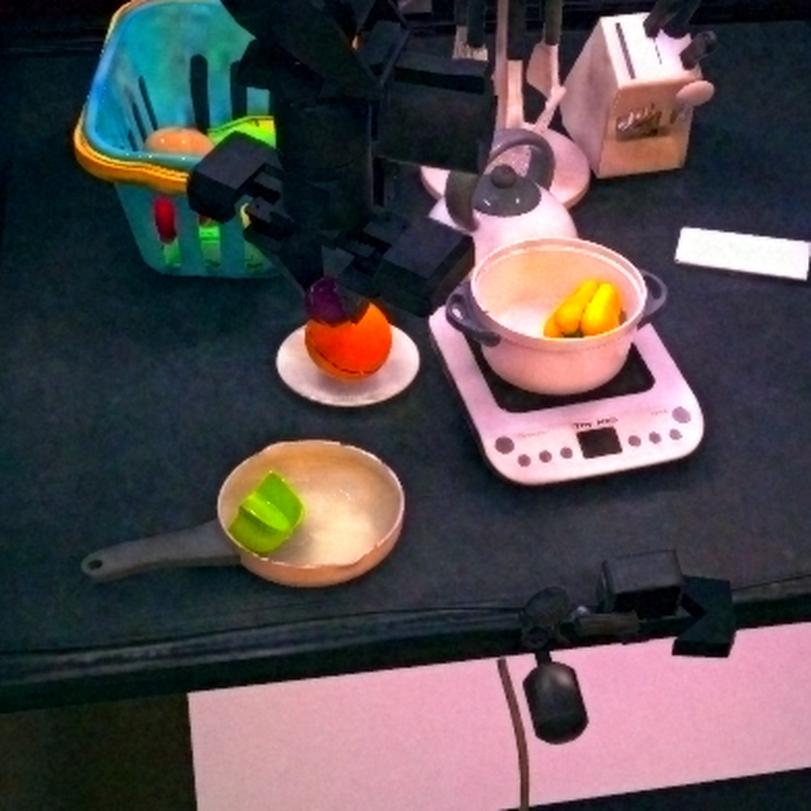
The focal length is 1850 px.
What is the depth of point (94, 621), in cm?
111.8
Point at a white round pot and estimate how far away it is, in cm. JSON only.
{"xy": [519, 283], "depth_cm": 131.3}
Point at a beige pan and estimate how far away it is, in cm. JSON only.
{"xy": [347, 500], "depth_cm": 121.0}
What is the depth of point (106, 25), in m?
1.65
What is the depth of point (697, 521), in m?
1.22
